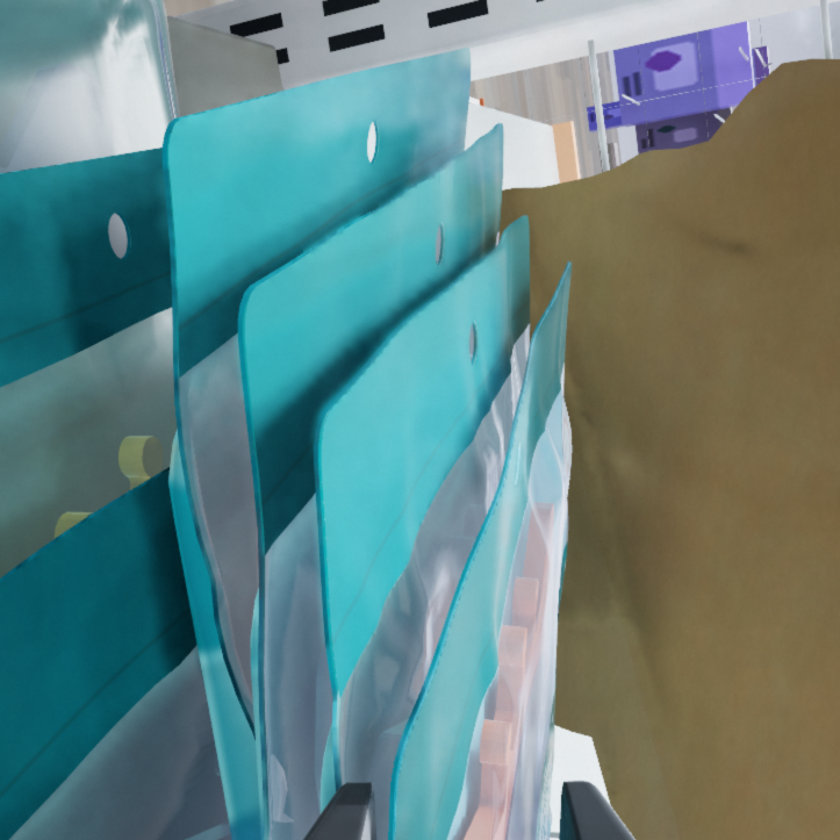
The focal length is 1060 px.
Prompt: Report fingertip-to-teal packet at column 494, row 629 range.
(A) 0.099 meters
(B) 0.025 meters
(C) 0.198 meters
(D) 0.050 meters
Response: (D)

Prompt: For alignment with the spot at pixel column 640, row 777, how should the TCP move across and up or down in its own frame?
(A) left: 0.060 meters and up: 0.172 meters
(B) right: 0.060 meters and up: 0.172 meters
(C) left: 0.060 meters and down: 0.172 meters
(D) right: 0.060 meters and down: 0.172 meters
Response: (D)

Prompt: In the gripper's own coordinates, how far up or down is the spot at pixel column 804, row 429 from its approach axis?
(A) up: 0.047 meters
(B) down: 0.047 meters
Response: (B)

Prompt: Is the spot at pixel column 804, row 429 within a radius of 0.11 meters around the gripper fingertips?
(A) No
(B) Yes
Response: (A)

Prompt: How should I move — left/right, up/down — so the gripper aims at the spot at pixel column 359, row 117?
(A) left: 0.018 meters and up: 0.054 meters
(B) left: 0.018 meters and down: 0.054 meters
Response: (A)

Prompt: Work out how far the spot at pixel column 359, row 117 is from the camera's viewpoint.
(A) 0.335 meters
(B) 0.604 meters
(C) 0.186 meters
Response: (C)

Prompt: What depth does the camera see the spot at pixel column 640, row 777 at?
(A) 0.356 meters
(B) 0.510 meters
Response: (A)

